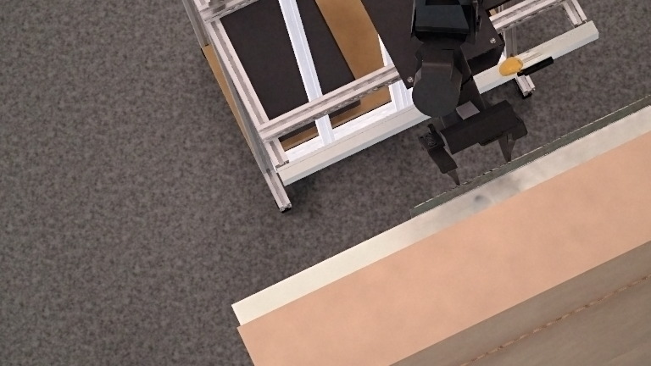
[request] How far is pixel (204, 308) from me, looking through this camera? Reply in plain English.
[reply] 11.6 ft or so.
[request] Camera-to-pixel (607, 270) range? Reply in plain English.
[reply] The camera is 7.8 ft from pixel (607, 270).
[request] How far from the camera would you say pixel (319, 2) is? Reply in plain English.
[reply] 11.8 ft, roughly.
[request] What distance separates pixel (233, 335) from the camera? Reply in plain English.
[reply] It's roughly 11.5 ft from the lens.
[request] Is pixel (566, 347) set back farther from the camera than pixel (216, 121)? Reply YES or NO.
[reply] NO
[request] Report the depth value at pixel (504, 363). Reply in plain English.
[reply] Pixel (504, 363) sits about 8.3 ft away.
